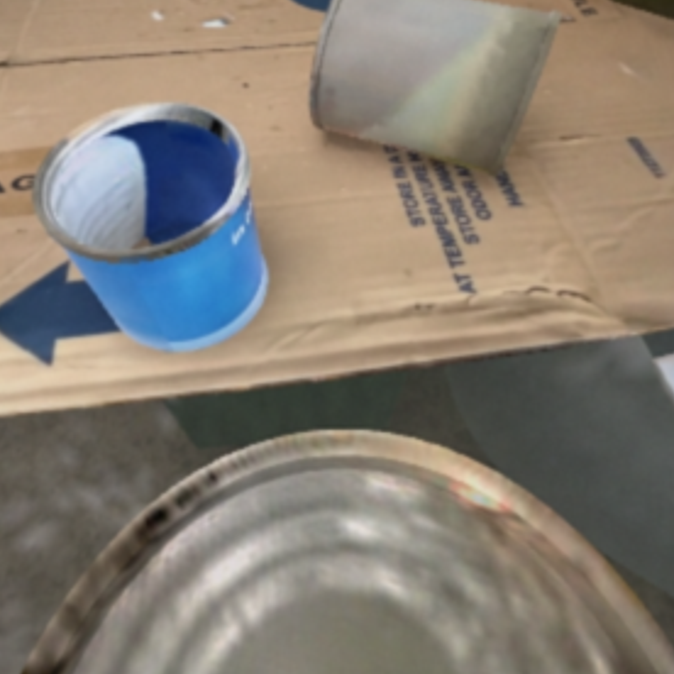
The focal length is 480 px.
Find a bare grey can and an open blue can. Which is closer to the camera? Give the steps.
Bare grey can: pixel (484, 69), depth ≈ 19.9 cm
Open blue can: pixel (203, 230), depth ≈ 13.8 cm
Depths: 13.8 < 19.9
Closer to the camera: open blue can
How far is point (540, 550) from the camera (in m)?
0.062
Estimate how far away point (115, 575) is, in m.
0.059
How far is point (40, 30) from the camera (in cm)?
32.1
